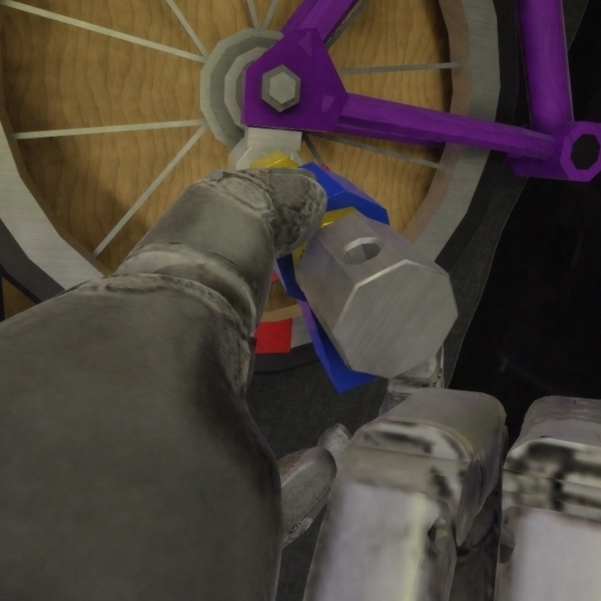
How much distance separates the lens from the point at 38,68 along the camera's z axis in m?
0.250

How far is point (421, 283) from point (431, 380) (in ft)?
0.134

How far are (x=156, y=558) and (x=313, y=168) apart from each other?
5.45 inches

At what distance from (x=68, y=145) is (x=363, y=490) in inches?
10.07

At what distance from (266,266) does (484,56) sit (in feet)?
0.756

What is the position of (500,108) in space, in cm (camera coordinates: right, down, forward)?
(10.3, -9.9, 27.3)

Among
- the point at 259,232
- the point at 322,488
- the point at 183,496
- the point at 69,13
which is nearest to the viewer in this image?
the point at 183,496

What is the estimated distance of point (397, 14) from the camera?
0.951 feet

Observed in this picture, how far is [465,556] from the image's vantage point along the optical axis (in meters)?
0.083

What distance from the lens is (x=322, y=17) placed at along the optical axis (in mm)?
207

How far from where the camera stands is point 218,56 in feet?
0.751

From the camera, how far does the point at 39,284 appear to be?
0.770 ft

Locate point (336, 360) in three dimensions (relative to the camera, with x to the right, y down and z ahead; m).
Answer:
(0.012, 0.019, 0.172)

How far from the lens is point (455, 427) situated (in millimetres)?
67

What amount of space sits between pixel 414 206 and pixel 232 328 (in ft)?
0.901

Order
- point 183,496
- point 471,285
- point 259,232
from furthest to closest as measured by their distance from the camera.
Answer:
point 471,285, point 259,232, point 183,496

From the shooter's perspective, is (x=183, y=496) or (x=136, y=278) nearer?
(x=183, y=496)

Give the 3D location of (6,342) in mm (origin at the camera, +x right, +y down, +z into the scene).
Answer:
(-27, 4, 49)

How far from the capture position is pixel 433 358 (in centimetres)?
14.2

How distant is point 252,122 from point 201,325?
0.164m

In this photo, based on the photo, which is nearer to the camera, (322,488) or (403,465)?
(403,465)

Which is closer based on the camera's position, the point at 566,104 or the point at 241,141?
the point at 241,141

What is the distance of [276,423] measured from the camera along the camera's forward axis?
35.1 cm
